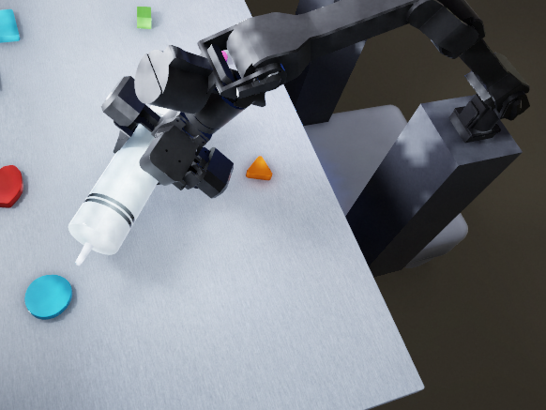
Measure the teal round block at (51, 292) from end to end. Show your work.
Actual span: about 5.7 cm
Edge pixels: (31, 313), (65, 279)
Apparent span = sqrt((65 - 31)^2 + (313 - 279)^2) = 48 px
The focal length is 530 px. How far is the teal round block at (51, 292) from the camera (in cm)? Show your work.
Depth = focal length * actual span / apparent span = 530 * 5.7 / 48 = 62.9 cm
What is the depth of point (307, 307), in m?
0.73
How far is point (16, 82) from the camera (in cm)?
85.6
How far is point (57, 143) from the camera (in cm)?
80.7
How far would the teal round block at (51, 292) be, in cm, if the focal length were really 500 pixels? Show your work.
Depth = focal length * actual span / apparent span = 500 * 5.7 / 48 = 59.4 cm
